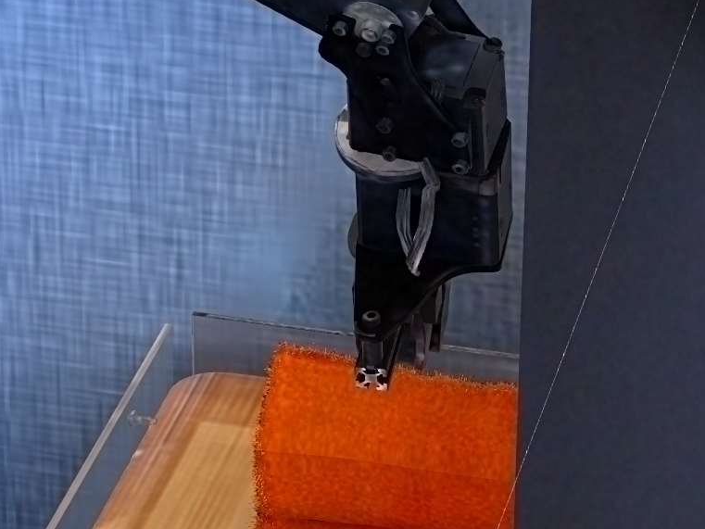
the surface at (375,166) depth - 113.0 centimetres.
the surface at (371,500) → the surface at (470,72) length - 20.4 centimetres.
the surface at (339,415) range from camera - 124.1 centimetres.
